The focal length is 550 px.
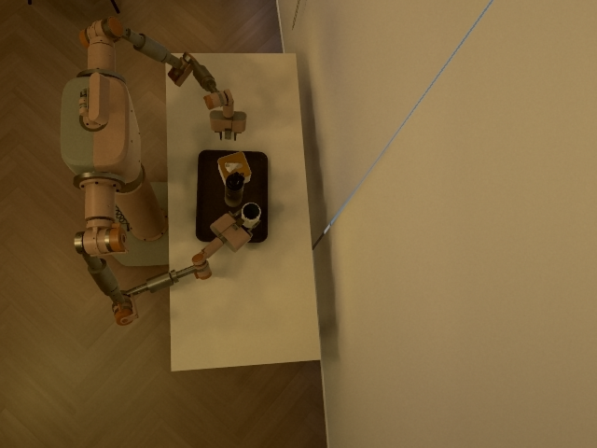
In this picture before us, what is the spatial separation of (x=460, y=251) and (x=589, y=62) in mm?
493

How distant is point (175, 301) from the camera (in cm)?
223.9

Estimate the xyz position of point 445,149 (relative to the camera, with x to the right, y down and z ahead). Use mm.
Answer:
(316, -159, 1185)

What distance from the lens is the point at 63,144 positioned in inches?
69.32

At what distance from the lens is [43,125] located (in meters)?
3.168

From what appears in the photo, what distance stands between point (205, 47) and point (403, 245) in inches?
95.16

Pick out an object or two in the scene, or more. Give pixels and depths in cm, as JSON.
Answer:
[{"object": "white cup", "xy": [250, 215], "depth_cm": 228.2}]

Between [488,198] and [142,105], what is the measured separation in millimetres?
2683

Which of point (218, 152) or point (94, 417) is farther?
point (94, 417)

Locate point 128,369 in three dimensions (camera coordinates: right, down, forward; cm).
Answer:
(-89.3, 76.1, 289.3)

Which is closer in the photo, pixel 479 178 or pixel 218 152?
pixel 479 178

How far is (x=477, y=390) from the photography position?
1.080m

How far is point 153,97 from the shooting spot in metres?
3.296

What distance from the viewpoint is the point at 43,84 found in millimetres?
3230

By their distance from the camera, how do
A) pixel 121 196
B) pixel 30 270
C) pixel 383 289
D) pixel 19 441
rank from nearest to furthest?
pixel 383 289 < pixel 121 196 < pixel 19 441 < pixel 30 270

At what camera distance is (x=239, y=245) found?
2.170 meters

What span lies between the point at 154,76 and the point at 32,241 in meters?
1.191

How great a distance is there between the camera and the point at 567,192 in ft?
2.543
